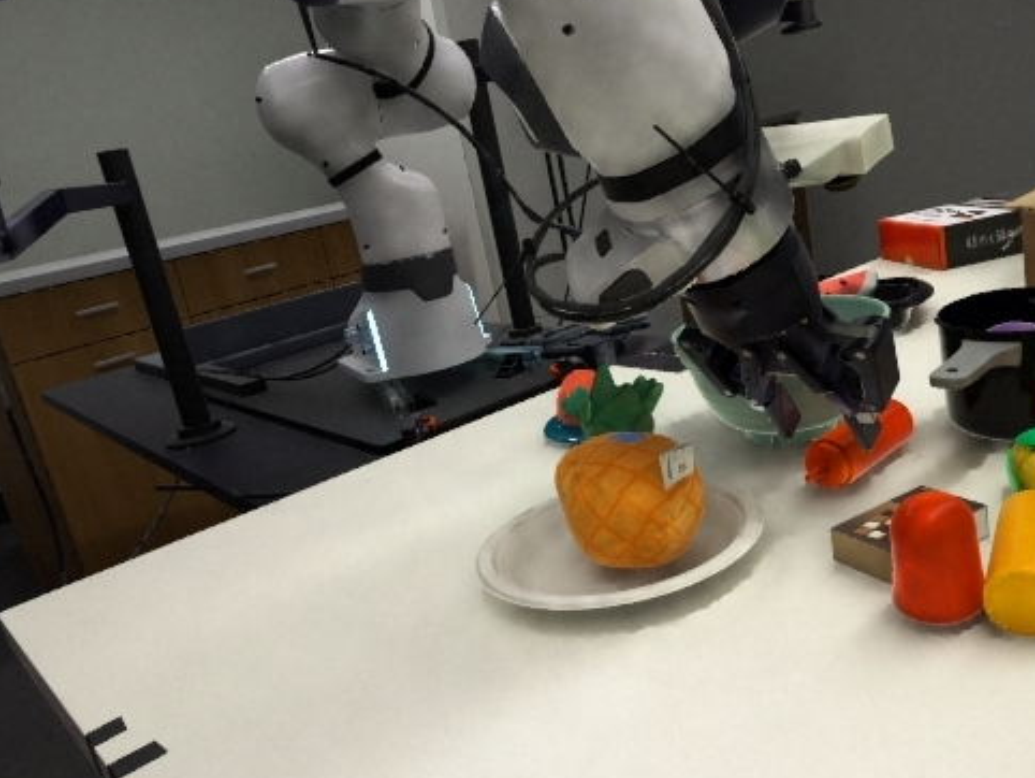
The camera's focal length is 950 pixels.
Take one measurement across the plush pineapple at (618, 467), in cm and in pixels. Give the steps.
Actual size: about 8.7 cm
Edge pixels: (567, 451), (704, 495)
Size in the image = sqrt((704 - 567)^2 + (495 - 451)^2) = 144 px
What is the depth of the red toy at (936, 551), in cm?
45.0
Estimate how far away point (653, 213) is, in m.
0.467
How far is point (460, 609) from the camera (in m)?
0.558
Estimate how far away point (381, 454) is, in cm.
102.6
